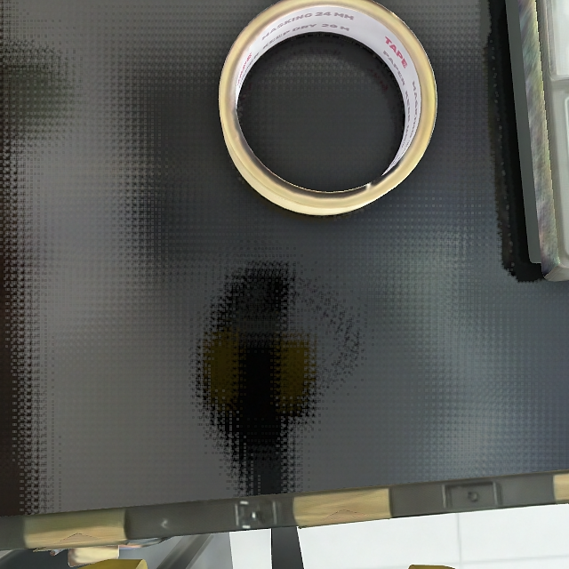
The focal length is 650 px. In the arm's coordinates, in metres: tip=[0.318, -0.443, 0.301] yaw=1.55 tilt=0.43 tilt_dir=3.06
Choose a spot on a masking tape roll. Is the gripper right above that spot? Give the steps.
Masking tape roll: at (415, 92)
Spot straight below the gripper: (267, 412)
Error right in the image ≈ 0.060 m
Error up in the image ≈ 0.139 m
Image right, in the arm's axes = (cos(yaw), sin(yaw)) = (cos(1.55), sin(1.55)) = (0.021, 1.000)
Image up, in the arm's axes = (-sin(yaw), cos(yaw)) = (-1.000, 0.021)
Move = error right × image right + error up × image up = 0.060 × (0.021, 1.000) + 0.139 × (-1.000, 0.021) = (-0.138, 0.063) m
Goal = tip + move = (0.318, -0.443) + (-0.138, 0.063) = (0.180, -0.380) m
Distance to move = √((-0.138)² + 0.063²) = 0.152 m
Lined up (within 0.02 m)? 0.152 ≥ 0.02, so no
